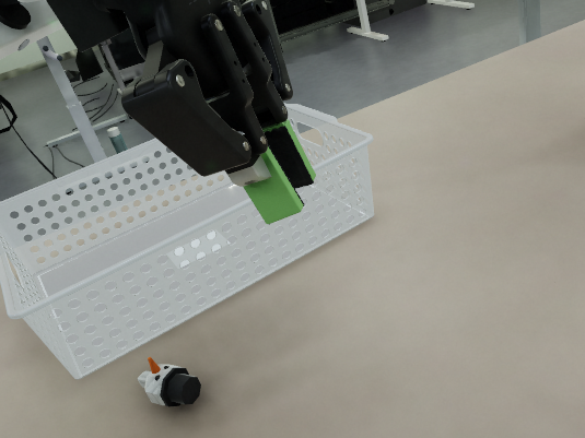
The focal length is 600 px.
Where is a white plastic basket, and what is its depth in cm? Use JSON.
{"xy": [63, 296], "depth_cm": 38.4}
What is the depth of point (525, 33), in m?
1.804
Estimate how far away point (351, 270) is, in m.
0.465
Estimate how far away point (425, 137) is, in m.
0.635
